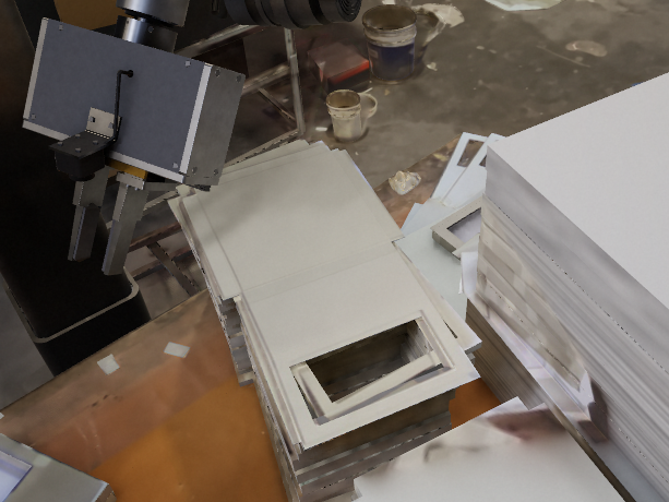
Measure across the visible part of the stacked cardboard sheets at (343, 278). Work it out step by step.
True span ~ 13.2 cm
Opposite edges: (253, 327), (397, 250)
Apparent span = sqrt((397 - 253)**2 + (327 - 250)**2) = 163 px
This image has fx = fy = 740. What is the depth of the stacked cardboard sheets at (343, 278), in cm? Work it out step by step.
Depth = focal length * true span / apparent span = 740 * 13.2 / 163 = 59.9 cm
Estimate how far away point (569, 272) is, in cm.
47.8
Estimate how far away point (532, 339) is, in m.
0.560
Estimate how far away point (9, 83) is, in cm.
79.8
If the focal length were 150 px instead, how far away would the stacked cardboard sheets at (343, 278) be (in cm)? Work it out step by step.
Depth = focal length * true span / apparent span = 150 * 13.2 / 163 = 12.1 cm
